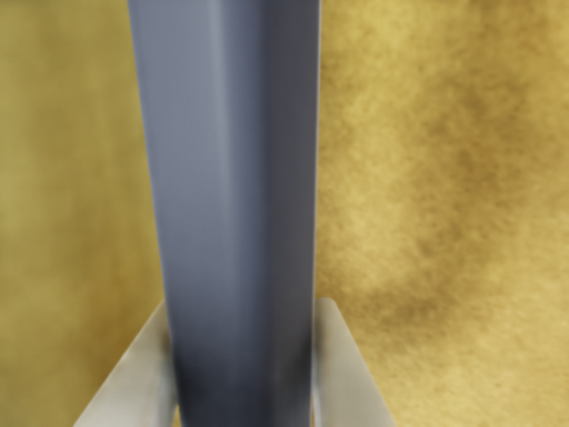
What depth does the camera see pixel column 268, row 413 at in centimetres? Roughly is fine. -> 10 centimeters.
Please report the distance between the lens and pixel column 166, row 242. In centimetres, please. Roughly is fine. -> 9 centimeters.
Please report the distance between the lens and pixel column 520, row 85. In centimetres, please. Roughly is fine. -> 19 centimeters.
Given pixel column 136, row 345 and pixel column 532, row 425, return the one farther from the camera. -> Pixel column 532, row 425.
Tell me if pixel column 326, row 142 is nearer to the camera than 10 centimeters. Return a boolean. -> False
What's the depth of pixel column 221, row 321 in this frame in centimetres? Roughly is fine. -> 9 centimeters.
Let me check the distance from pixel column 166, row 242 to pixel column 136, row 345. In centimetres, please. Roughly is fine. -> 3 centimeters.
